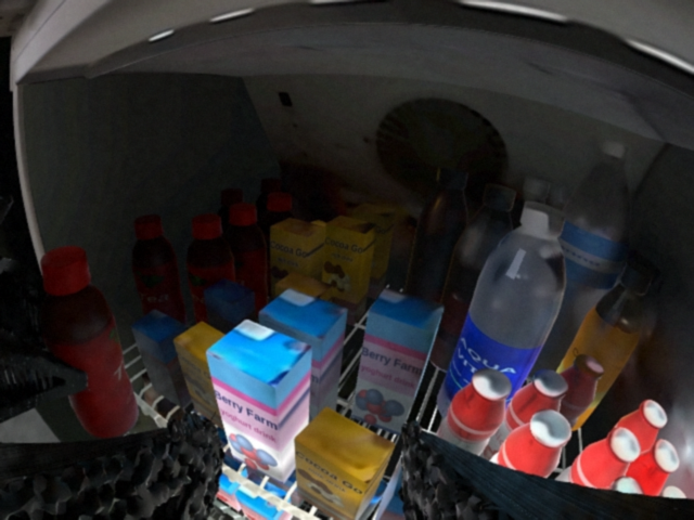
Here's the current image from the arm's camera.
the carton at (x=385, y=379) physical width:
4.7 centimetres
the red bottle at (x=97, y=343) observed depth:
14.2 centimetres
